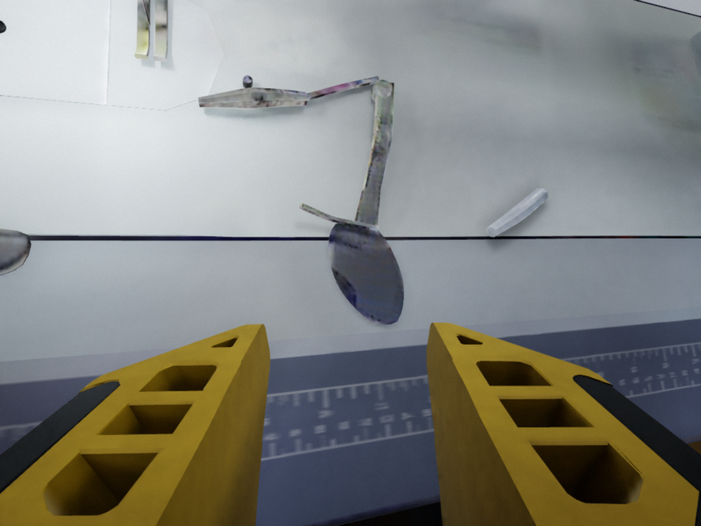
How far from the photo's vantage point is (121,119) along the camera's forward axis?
0.501 ft

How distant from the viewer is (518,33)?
0.23m

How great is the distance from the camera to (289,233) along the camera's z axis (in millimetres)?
165

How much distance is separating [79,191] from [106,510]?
13.0 centimetres

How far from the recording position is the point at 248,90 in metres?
0.16

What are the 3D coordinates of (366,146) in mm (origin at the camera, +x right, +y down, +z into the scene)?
(8, -58, 183)

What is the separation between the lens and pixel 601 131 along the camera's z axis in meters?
0.23

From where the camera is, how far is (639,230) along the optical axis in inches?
8.98

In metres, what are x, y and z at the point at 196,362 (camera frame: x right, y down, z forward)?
(-0.030, 0.020, 0.073)

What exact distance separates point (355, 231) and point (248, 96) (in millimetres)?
74

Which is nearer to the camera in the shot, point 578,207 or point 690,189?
point 578,207

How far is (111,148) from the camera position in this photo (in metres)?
0.15

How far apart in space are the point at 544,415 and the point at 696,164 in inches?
11.65

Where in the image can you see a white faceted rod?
(500, 225)

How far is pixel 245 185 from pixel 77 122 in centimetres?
6.8

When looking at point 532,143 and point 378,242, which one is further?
point 532,143

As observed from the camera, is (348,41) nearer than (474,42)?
Yes

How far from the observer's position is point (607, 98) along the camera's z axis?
24.0 centimetres
